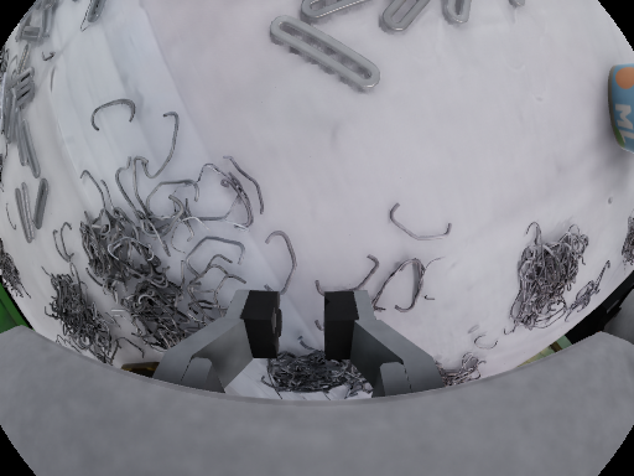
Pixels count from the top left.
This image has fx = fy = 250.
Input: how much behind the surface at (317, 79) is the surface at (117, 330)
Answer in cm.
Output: about 7.5 centimetres
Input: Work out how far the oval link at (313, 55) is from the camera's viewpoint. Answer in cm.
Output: about 9.5 centimetres
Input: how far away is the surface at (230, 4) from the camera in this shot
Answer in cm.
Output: about 8.5 centimetres
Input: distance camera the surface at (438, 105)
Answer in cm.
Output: about 10.7 centimetres
